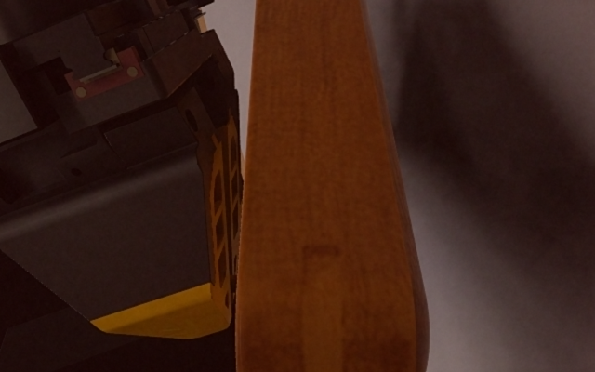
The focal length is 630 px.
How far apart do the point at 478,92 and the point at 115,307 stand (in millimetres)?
129

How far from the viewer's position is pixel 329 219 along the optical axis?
76 mm

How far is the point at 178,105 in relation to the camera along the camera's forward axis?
0.487 feet

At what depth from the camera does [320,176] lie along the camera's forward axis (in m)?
0.082

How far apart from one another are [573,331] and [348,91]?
0.458 ft

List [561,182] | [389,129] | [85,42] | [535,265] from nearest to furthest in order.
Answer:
[389,129]
[85,42]
[561,182]
[535,265]

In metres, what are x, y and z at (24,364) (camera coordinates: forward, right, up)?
(1.536, -0.670, -0.437)

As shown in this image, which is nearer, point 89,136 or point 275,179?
point 275,179

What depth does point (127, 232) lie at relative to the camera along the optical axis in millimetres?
156

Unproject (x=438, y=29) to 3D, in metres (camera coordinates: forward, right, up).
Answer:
(0.212, 0.048, 0.053)

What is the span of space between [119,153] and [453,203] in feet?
0.429

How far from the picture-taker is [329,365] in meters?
0.068

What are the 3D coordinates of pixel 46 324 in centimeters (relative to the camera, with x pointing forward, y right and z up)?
(185.2, -74.2, -40.9)

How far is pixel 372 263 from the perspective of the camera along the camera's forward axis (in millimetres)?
71

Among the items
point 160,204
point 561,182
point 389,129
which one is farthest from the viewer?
point 561,182

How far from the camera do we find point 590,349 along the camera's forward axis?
0.190m

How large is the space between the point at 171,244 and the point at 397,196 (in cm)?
9.0

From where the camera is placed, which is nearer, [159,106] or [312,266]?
[312,266]

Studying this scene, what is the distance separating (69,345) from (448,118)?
1566 mm

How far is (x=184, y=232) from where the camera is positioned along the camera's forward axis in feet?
0.509

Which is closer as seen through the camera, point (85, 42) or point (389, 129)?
point (389, 129)

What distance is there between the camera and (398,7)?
230 mm
